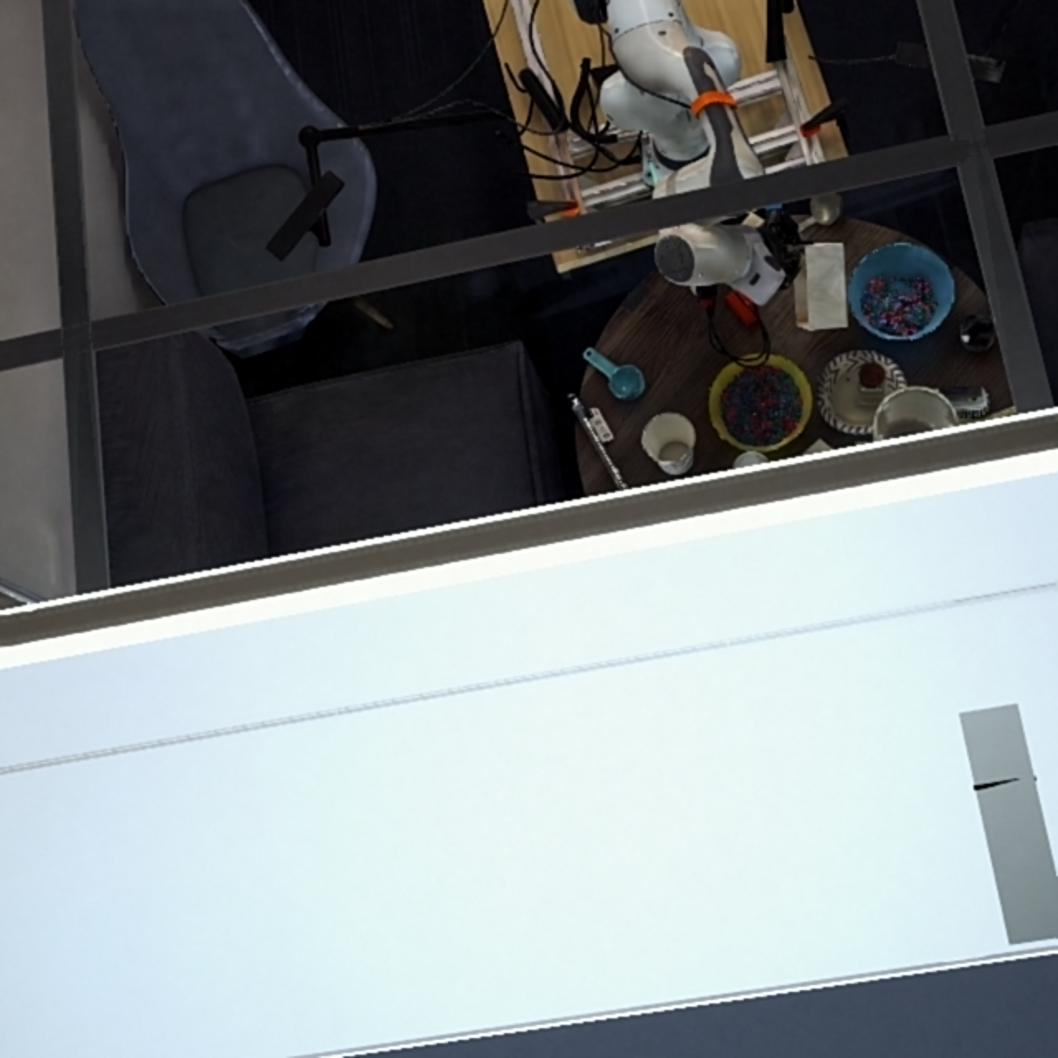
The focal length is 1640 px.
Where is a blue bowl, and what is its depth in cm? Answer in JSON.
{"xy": [931, 270], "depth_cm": 279.2}
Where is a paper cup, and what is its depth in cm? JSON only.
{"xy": [675, 432], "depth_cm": 280.0}
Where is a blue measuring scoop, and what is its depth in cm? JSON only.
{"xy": [622, 381], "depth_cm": 288.3}
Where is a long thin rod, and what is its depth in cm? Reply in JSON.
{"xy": [594, 420], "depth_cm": 287.6}
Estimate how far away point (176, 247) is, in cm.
391.4
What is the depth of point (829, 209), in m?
2.891
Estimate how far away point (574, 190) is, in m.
3.244
